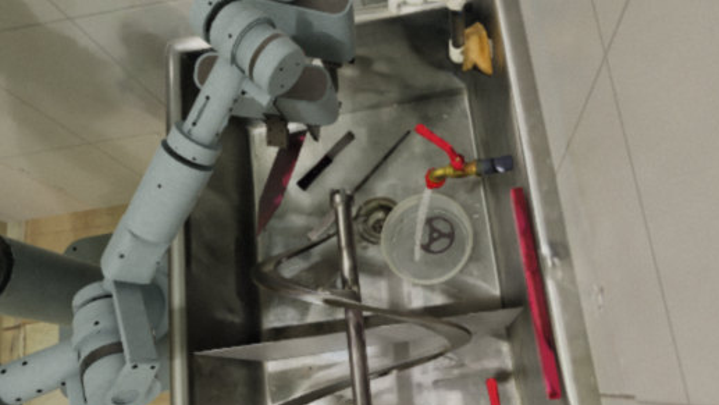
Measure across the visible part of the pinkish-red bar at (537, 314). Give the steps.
Physical size ≈ 30.2 cm
Opposite edges: (515, 188), (553, 399)
Size in pixels = √((553 − 515)² + (399 − 188)²) = 214 px
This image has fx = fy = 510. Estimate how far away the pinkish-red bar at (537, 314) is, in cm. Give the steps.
Depth = focal length × physical size ÷ size in pixels = 510 × 30.2 ÷ 214 = 72.0 cm
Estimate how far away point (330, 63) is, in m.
0.688
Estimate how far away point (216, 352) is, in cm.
96.6
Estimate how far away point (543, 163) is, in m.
0.727
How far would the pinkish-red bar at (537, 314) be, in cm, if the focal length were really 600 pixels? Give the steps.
Depth = focal length × physical size ÷ size in pixels = 600 × 30.2 ÷ 214 = 84.7 cm
